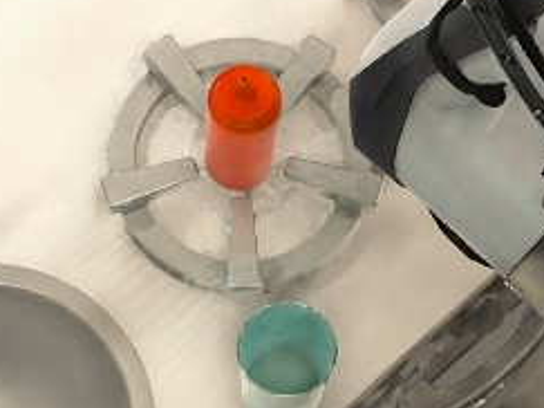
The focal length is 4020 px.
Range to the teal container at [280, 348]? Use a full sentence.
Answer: Seen from the camera, the teal container at [280, 348] lies at a depth of 1.96 metres.
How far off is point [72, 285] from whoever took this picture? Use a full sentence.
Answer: Measured from the camera, point [72, 285] is 1.97 metres away.
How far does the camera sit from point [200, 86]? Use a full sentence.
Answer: The depth of point [200, 86] is 1.98 metres.
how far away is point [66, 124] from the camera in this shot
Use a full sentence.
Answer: The camera is separated from point [66, 124] by 2.00 metres.
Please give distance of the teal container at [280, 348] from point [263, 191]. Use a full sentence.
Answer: The estimated distance from point [263, 191] to the teal container at [280, 348] is 0.08 metres.
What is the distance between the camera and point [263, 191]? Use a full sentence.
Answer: From the viewpoint of this photo, point [263, 191] is 1.98 metres away.
